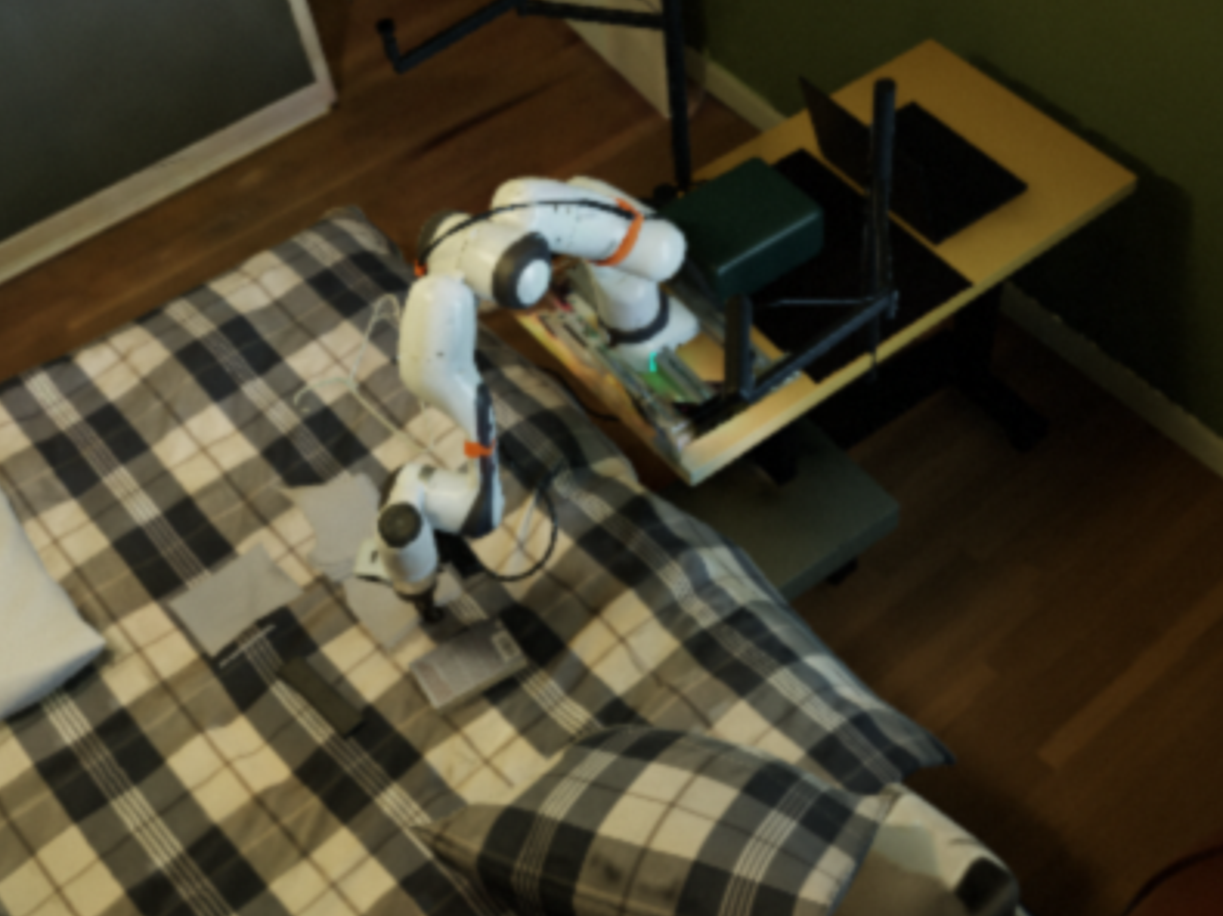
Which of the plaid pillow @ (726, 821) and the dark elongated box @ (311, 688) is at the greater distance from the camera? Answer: The dark elongated box.
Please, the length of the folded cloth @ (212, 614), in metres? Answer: Roughly 0.19 metres.
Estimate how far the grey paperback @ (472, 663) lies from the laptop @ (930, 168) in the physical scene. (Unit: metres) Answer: Roughly 1.34 metres.
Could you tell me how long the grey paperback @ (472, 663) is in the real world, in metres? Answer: Roughly 0.17 metres.
